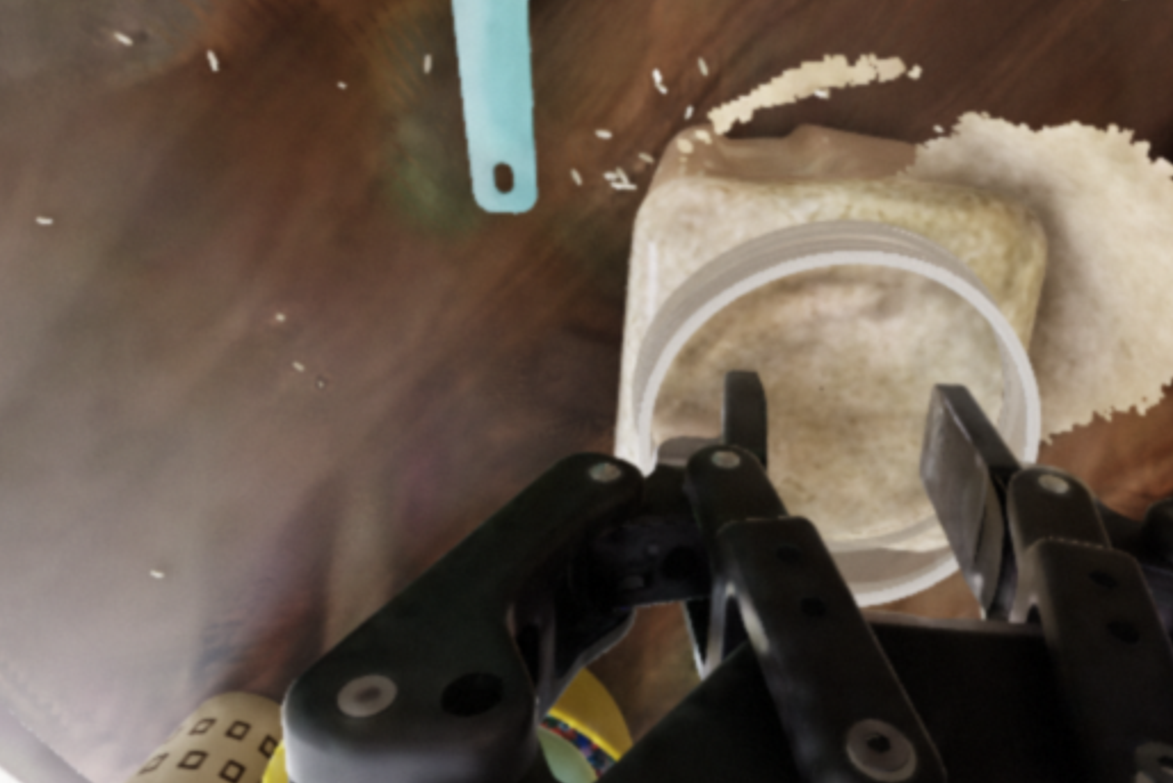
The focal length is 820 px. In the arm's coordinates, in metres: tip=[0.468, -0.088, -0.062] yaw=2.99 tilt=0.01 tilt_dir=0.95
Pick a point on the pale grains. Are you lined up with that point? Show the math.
Pale grains: at (1135, 265)
Where the gripper would land: (824, 369)
Offset right in the image: about 0.064 m
Offset up in the image: about 0.034 m
Image right, in the arm's axes = (cos(yaw), sin(yaw)) = (cos(2.99), sin(2.99)) = (-0.989, 0.151)
Image up, in the arm's axes = (-sin(yaw), cos(yaw)) = (-0.151, -0.989)
Move = offset right * image right + offset up * image up = 0.064 * (-0.989, 0.151) + 0.034 * (-0.151, -0.989) = (-0.068, -0.024) m
Target = tip + move = (0.468, -0.088) + (-0.068, -0.024) = (0.400, -0.112) m
Distance to move = sqrt((-0.068)^2 + (-0.024)^2) = 0.072 m
Lined up (within 0.02 m)? 0.072 >= 0.02, so no
